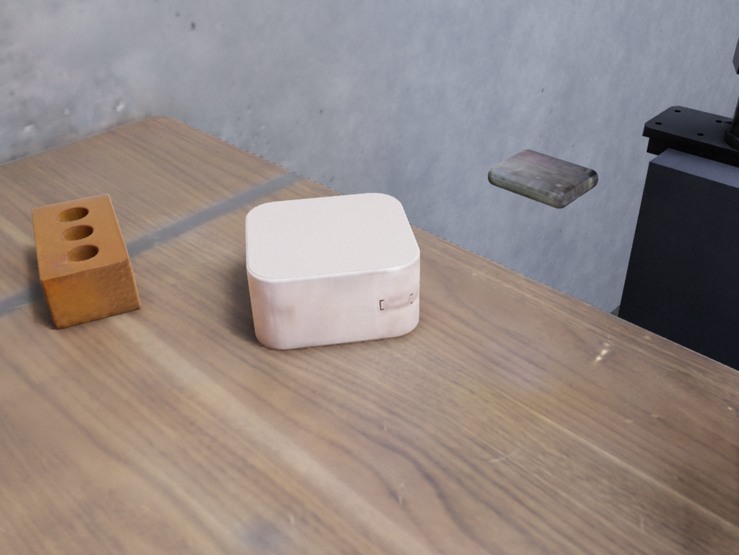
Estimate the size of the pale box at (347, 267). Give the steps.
True size ≈ 10.1 cm
Endpoints: (247, 279), (420, 260)
Size in the image = √((420 - 247)² + (279 - 260)²) = 174 px
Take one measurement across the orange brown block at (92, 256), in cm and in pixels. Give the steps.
True size ≈ 5.4 cm
Endpoints: (39, 270), (126, 248)
Size in the image = √((126 - 39)² + (270 - 248)²) = 90 px
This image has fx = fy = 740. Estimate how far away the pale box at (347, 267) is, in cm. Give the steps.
Distance = focal length · true size / size in the image = 740 · 10.1 / 174 = 43.0 cm
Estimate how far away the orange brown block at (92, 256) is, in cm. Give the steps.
Distance = focal length · true size / size in the image = 740 · 5.4 / 90 = 44.4 cm
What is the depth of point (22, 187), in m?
0.64
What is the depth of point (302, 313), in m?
0.44
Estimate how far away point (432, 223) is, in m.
1.20
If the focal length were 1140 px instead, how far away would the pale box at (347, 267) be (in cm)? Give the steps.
Distance = focal length · true size / size in the image = 1140 · 10.1 / 174 = 66.2 cm
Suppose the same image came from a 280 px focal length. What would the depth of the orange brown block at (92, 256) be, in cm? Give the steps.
Distance = focal length · true size / size in the image = 280 · 5.4 / 90 = 16.8 cm
